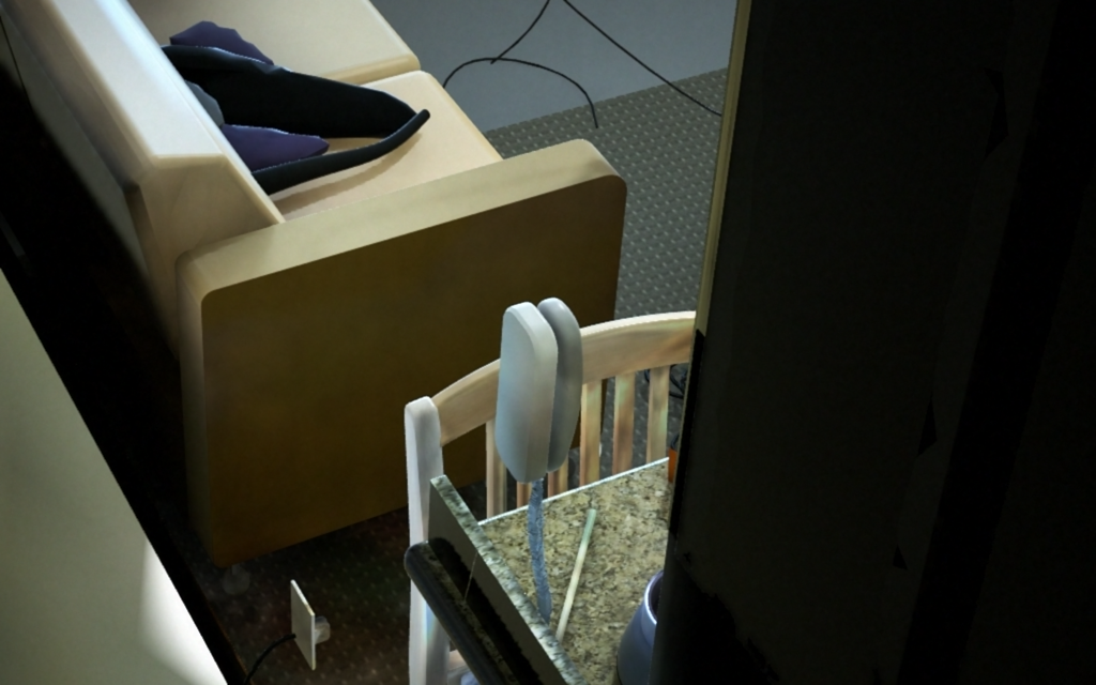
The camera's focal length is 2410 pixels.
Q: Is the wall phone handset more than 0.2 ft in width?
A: Yes
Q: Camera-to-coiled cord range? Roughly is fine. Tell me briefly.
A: Looks like 8 ft.
